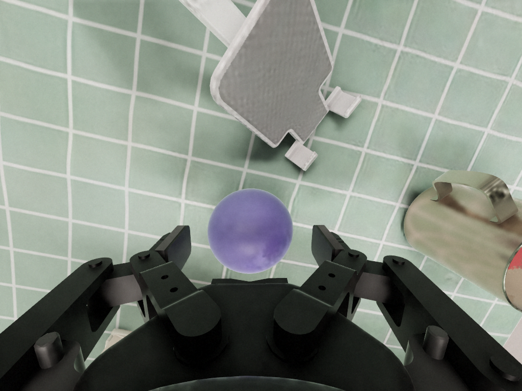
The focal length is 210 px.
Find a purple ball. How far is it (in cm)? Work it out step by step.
Position in the image: (243, 219)
Edges: (207, 231), (293, 231)
Size in the image = 293 - 207 = 86 px
Actual size ≈ 5.8 cm
Distance from the camera = focal length · actual size / size in the image = 210 · 5.8 / 86 = 14.2 cm
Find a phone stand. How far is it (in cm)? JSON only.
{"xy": [285, 52], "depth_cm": 10.7}
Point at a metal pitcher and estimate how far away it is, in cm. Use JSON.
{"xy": [473, 223], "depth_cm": 13.8}
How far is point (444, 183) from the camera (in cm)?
15.5
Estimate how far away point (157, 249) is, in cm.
10.7
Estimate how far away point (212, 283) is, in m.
0.083
